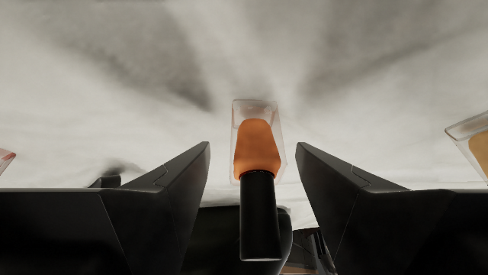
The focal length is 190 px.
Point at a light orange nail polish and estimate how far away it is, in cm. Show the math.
Location: (251, 144)
Edges: (230, 142), (283, 142)
Size in the image = 283 - 230 = 53 px
True size ≈ 2.6 cm
Depth = focal length × true size / size in the image = 190 × 2.6 / 53 = 9.3 cm
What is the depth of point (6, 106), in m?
0.114
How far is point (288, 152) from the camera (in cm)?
16.5
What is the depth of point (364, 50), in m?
0.088
